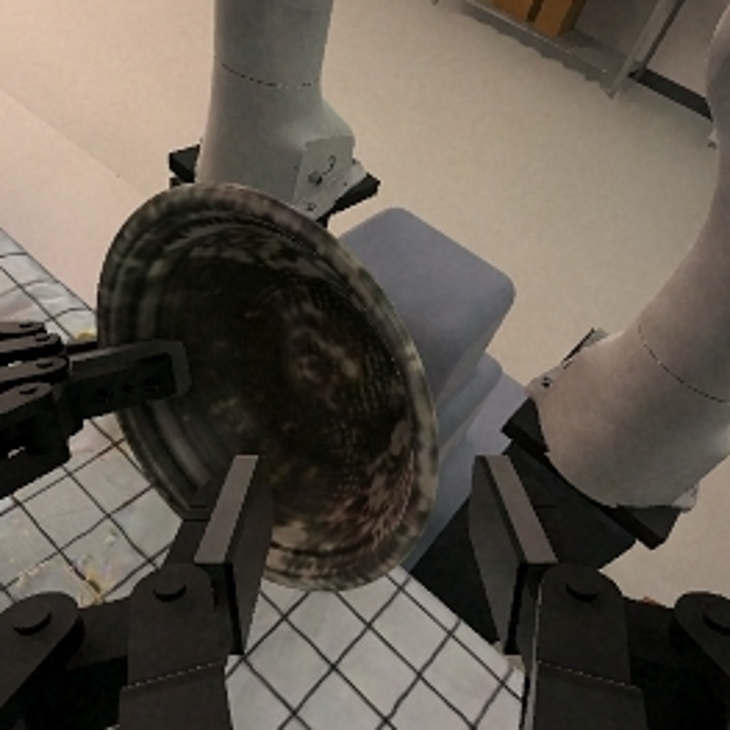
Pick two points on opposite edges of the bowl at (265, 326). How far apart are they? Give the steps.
Physical span ~ 12.9 cm
Edges: (168, 189), (366, 585)
Span in pixels = sqrt((366 - 168)**2 + (585 - 189)**2) = 443 px
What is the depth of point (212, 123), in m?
0.615
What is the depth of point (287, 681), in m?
0.380
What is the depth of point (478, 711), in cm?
39.5
